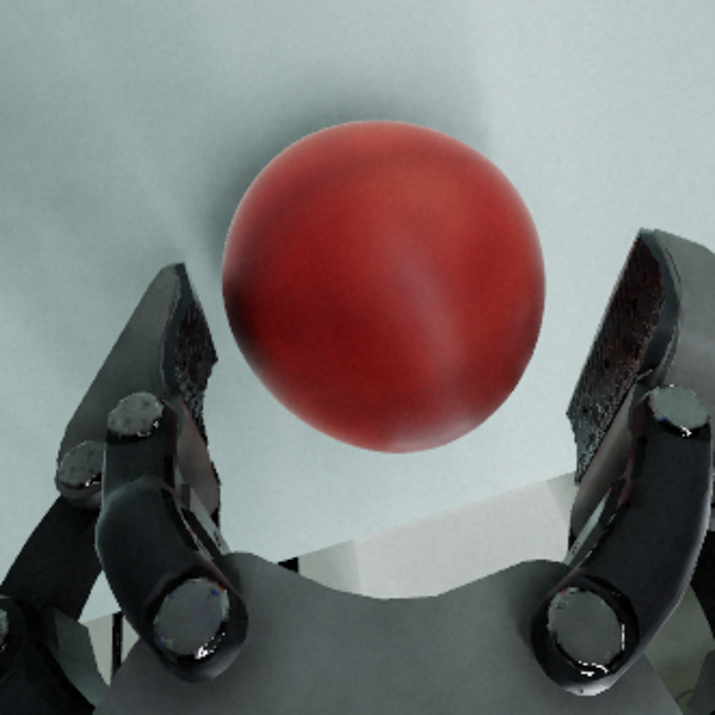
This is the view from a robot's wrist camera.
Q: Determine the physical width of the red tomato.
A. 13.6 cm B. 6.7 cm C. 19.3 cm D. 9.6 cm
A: B. 6.7 cm
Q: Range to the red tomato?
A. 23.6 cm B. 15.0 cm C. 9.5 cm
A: C. 9.5 cm
